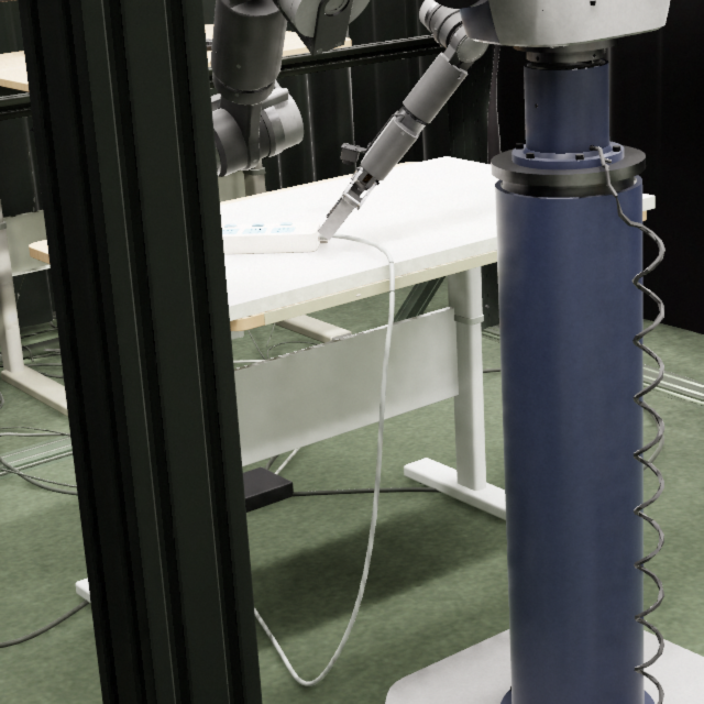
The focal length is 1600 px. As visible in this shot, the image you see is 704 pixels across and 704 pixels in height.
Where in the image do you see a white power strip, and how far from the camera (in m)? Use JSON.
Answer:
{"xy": [303, 233], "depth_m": 2.285}

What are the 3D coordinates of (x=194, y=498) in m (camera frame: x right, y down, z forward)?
(-0.099, 0.092, 1.000)

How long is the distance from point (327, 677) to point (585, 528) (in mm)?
591

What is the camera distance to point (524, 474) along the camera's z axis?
2012mm

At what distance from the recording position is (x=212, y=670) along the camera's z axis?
3.412 feet

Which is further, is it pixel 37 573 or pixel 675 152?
pixel 675 152

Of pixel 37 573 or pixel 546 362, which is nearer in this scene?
pixel 546 362

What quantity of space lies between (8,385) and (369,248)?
1720mm

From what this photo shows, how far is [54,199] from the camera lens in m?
0.97

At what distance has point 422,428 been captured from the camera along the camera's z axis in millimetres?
3365

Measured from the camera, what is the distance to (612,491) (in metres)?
1.99

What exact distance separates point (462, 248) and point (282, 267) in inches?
10.41

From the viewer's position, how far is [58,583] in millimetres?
2764

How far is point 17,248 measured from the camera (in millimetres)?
3761

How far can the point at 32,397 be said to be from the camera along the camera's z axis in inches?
145.31

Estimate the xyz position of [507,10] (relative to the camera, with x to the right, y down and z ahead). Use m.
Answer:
(0.175, -0.384, 1.794)

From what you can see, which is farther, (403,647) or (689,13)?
(689,13)

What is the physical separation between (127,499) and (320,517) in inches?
78.55
